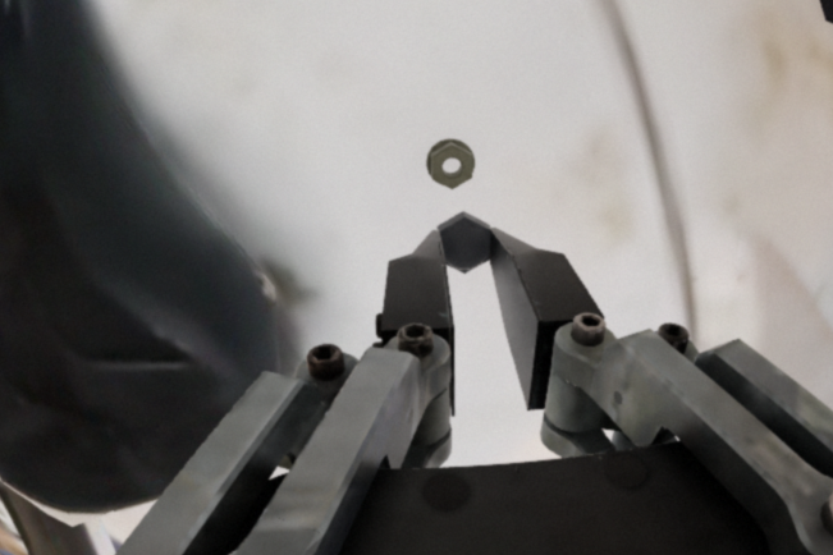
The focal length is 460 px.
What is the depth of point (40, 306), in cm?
11.2
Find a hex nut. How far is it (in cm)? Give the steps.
Position in the image: (440, 155)
Opposite edges: (451, 143), (451, 188)
Size in pixels = 188 − 143 = 45 px
Real size ≈ 1.6 cm
Depth = focal length × real size ÷ size in pixels = 460 × 1.6 ÷ 45 = 16.4 cm
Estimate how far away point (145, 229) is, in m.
0.137
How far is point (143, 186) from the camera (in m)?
0.138
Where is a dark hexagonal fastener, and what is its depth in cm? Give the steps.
Position in the image: (463, 242)
Opposite edges: (459, 212), (473, 268)
Size in pixels = √((473 − 459)² + (268 − 212)²) = 58 px
Real size ≈ 1.6 cm
Depth = focal length × real size ÷ size in pixels = 460 × 1.6 ÷ 58 = 12.7 cm
